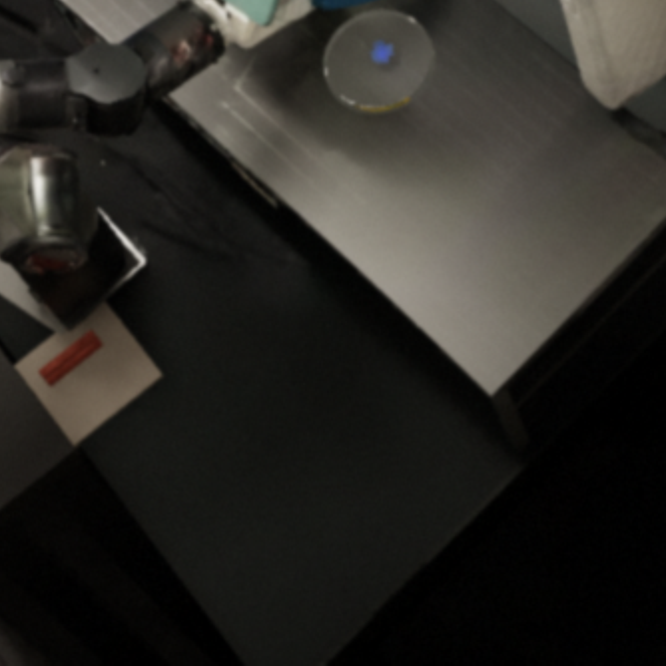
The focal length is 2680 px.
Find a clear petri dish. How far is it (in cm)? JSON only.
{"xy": [363, 62], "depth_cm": 227.3}
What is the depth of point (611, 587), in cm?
293.0
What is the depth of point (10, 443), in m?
2.377
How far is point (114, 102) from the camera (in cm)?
212.1
